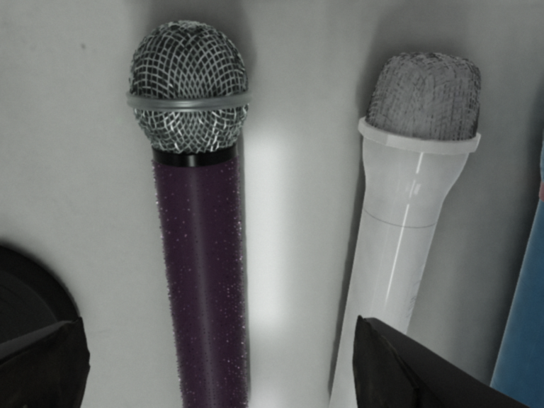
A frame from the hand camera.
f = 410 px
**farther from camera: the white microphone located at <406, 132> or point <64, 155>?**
point <64, 155>

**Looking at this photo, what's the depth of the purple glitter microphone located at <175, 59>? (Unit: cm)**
15.0

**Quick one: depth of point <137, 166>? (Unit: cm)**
21.3

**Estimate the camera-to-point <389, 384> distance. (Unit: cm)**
6.9

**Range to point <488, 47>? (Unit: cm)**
19.2

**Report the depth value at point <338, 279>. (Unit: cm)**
23.7

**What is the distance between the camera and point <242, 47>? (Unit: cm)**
19.2

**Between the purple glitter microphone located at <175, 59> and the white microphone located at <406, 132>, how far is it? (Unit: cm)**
9.2

